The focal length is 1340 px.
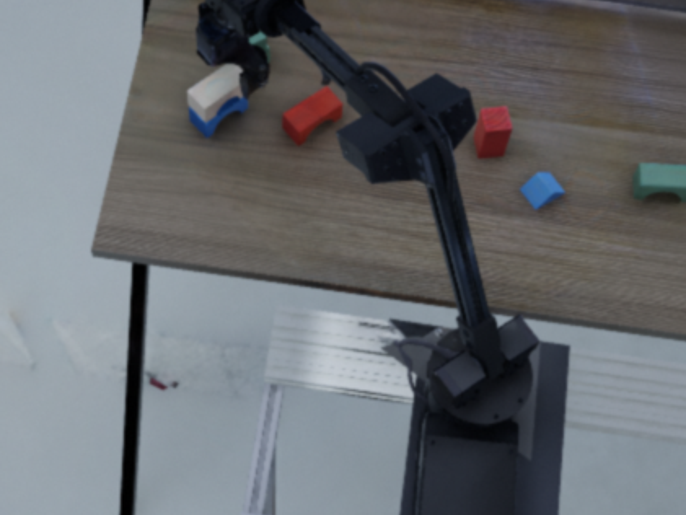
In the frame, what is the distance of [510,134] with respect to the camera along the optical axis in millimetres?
1471

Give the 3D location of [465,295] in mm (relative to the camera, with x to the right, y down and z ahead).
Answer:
(105, 33, 1149)

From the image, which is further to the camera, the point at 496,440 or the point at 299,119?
the point at 299,119

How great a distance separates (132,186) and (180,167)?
55 mm

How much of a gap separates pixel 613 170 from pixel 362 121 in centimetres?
46.8

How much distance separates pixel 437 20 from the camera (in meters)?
1.531

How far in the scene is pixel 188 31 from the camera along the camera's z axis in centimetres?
150.9

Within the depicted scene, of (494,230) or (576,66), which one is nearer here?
(494,230)

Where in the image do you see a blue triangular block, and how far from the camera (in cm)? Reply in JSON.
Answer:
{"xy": [545, 188], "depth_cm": 142.4}

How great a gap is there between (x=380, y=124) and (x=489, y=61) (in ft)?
1.553

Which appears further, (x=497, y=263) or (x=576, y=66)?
(x=576, y=66)

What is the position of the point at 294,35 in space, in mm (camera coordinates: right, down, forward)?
(-43, -193, 1164)

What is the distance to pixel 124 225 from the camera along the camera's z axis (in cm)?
140.1

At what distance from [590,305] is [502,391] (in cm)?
19.5

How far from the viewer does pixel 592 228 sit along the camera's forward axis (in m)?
1.425

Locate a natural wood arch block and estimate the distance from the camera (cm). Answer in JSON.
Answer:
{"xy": [225, 77], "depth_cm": 141.6}

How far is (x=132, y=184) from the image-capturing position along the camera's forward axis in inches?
55.97

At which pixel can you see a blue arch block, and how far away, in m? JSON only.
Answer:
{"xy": [211, 126], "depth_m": 1.435}

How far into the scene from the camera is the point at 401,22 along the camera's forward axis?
152.8cm

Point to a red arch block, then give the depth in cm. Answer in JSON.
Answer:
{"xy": [331, 108], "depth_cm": 143.9}

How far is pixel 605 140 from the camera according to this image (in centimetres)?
147.3

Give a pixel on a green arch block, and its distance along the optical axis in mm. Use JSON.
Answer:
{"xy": [647, 175], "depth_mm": 1421}
